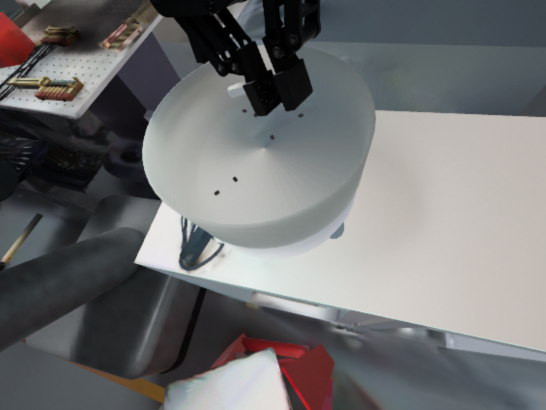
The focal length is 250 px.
the connector block located at (128, 28) or the spot at (160, 12) nearer to camera
Answer: the spot at (160, 12)
What's the z-distance of the spot at (330, 182) from the camera?
Answer: approx. 0.310 m
Tell me the distance from the camera to the dark looped cable located at (202, 240).
Answer: approx. 0.390 m
